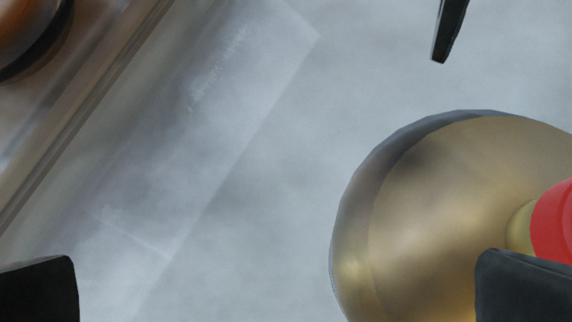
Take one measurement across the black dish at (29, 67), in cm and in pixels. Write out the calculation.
Physical size ≈ 6.5 cm
Edges: (10, 84), (74, 6)
Size in the image = √((74 − 10)² + (84 − 6)²) = 101 px
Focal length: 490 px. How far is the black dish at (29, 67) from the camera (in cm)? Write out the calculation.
Distance from the camera = focal length × physical size ÷ size in the image = 490 × 6.5 ÷ 101 = 31.5 cm
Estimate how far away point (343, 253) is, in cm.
21.2
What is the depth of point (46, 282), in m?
0.071
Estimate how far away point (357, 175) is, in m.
0.225
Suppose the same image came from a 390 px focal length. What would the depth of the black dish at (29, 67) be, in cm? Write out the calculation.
Distance from the camera = focal length × physical size ÷ size in the image = 390 × 6.5 ÷ 101 = 25.1 cm
